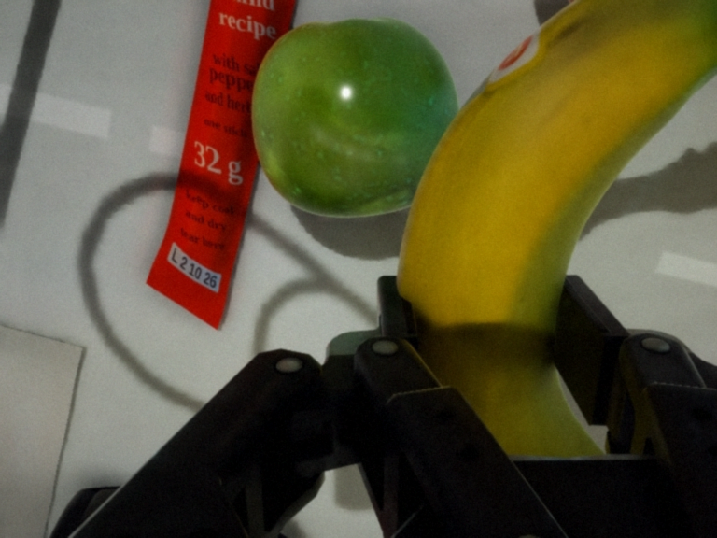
Operator: What depth would a depth sensor at the camera report for the green apple at (361, 77)? Roughly is fine. Answer in a sentence.
Robot: From the lens, the green apple at (361, 77) is about 7in away.
Operator: distance camera the spot at (563, 206)
Roughly is fine. Answer in a sentence.
Robot: The picture puts the spot at (563, 206) at a depth of 5in.
Operator: dist the spot at (563, 206) to the green apple at (361, 77)? Roughly is fine. Answer in a sentence.
Robot: The vector from the spot at (563, 206) to the green apple at (361, 77) has a length of 3in.
Operator: distance camera the spot at (578, 289)
Roughly is fine. Answer in a sentence.
Robot: The distance from the camera to the spot at (578, 289) comes out to 6in.
Operator: How far does the camera sit from the spot at (354, 426)? Roughly is fine. Answer in a sentence.
Robot: Seen from the camera, the spot at (354, 426) lies at a depth of 5in.
Operator: Please tell me the depth of the spot at (85, 206) as seen from the camera. Roughly is fine. Answer in a sentence.
Robot: The distance from the camera to the spot at (85, 206) comes out to 11in.
